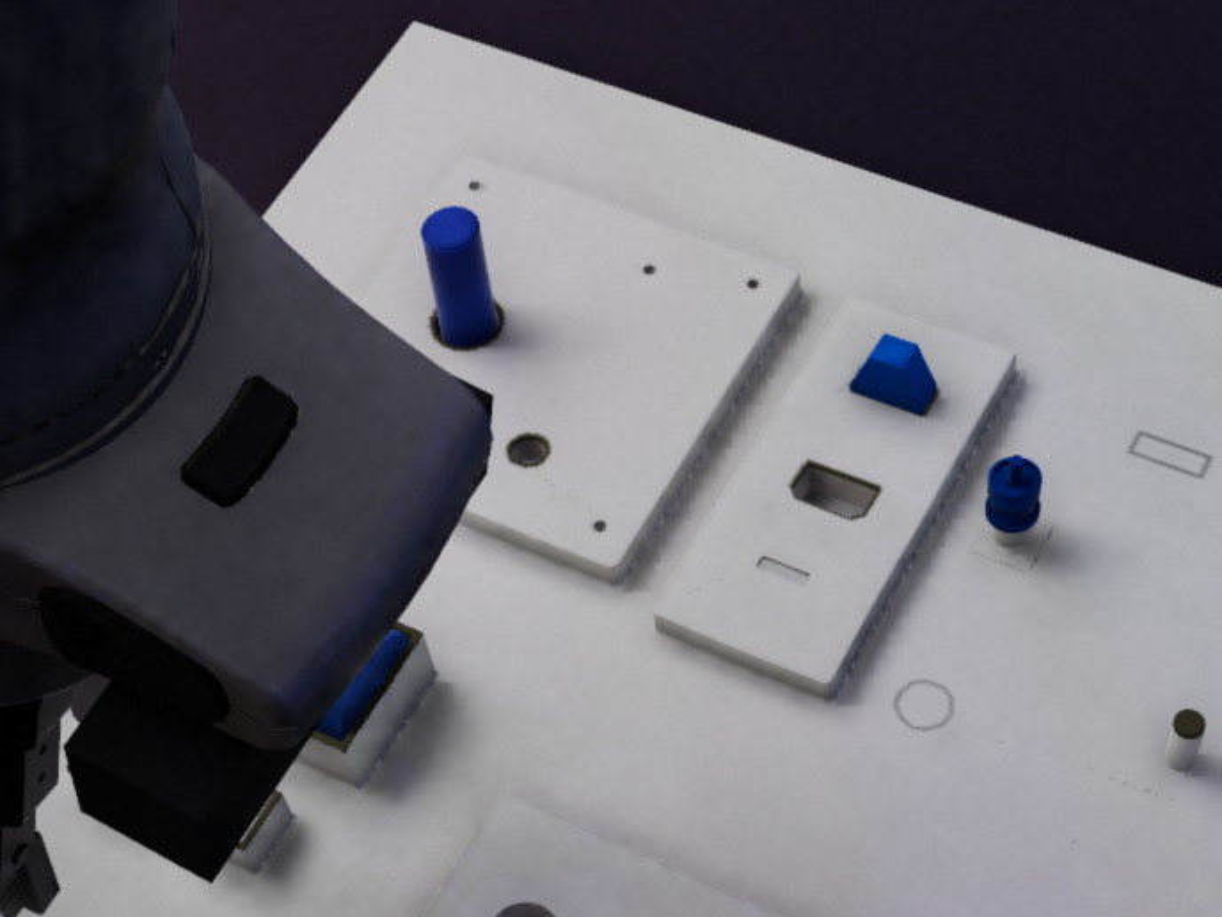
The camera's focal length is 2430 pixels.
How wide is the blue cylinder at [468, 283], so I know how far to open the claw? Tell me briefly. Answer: Somewhere near 16 mm.
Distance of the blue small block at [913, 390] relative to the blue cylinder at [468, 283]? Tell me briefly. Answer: Around 123 mm.
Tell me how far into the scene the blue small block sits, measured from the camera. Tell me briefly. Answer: Looks like 640 mm.
